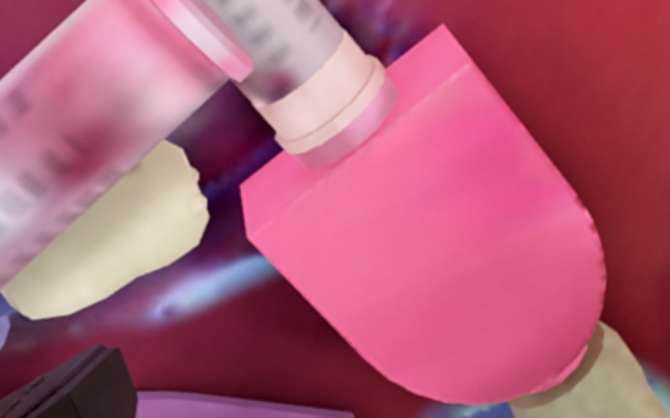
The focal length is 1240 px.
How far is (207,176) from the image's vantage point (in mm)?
240

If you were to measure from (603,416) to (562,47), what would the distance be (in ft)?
0.24

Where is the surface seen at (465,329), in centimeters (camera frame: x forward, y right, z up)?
(23.0, 2.4, -2.2)

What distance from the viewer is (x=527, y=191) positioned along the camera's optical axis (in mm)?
220

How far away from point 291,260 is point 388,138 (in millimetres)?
28

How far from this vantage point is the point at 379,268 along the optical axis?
0.731ft

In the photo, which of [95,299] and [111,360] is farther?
[95,299]

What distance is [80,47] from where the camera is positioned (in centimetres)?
16.4

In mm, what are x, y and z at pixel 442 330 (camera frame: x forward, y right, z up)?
(229, 20, -23)

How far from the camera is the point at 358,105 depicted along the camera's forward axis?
0.21 meters

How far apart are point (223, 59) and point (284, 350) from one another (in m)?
0.10

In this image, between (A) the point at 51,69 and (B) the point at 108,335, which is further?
(B) the point at 108,335

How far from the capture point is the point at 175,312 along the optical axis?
0.25 m

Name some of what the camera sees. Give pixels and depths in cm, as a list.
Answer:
- pink toy [388,185]: 21.7 cm

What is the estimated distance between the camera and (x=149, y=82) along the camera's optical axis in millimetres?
164

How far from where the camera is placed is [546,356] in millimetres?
234

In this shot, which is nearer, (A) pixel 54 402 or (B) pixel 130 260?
(A) pixel 54 402
